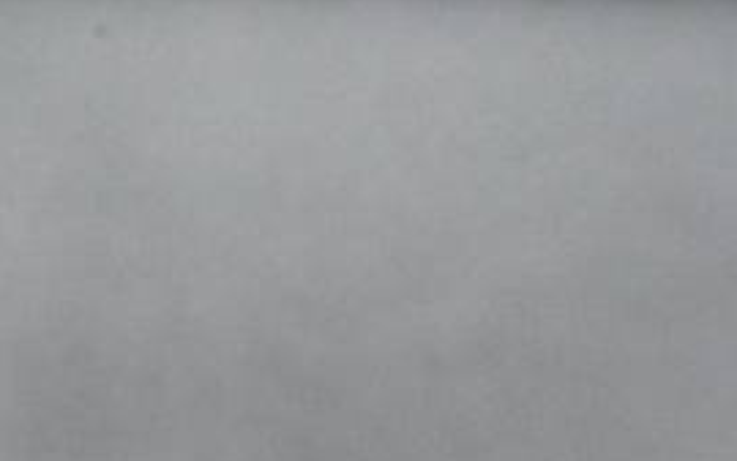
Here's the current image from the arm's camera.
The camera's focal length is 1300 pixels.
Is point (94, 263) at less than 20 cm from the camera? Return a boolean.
false
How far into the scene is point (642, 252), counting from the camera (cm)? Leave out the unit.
27.7
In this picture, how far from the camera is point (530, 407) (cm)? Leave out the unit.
26.7
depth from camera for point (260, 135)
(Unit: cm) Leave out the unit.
29.0
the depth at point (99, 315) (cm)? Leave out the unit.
27.8
